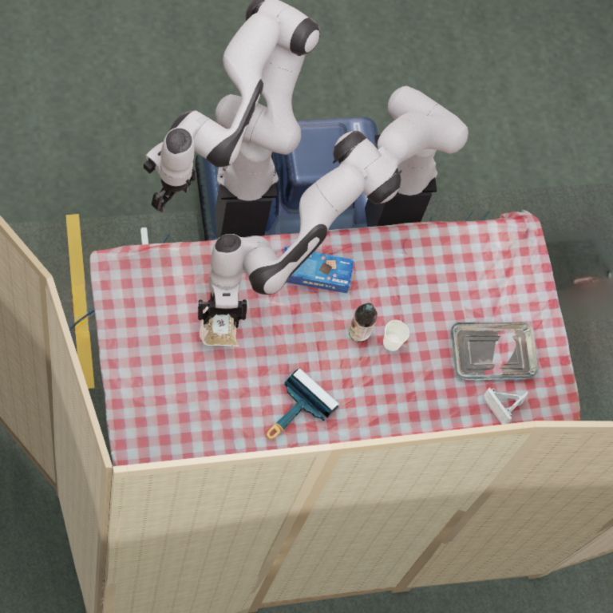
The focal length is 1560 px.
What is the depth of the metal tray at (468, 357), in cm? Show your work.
Real span ≈ 25.3 cm
Opposite edges: (452, 351), (536, 351)
Span in the image = 536 - 452 = 84 px
Distance = focal length · real span / span in the image = 1560 · 25.3 / 84 = 469.9 cm
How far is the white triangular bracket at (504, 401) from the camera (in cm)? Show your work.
Real span ≈ 9.7 cm
Opposite edges: (487, 389), (514, 408)
Span in the image = √((514 - 487)² + (408 - 389)²) = 33 px
Distance = focal length · real span / span in the image = 1560 · 9.7 / 33 = 458.5 cm
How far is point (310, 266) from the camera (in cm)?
464.2
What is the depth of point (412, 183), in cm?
478.9
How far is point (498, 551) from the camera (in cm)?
466.5
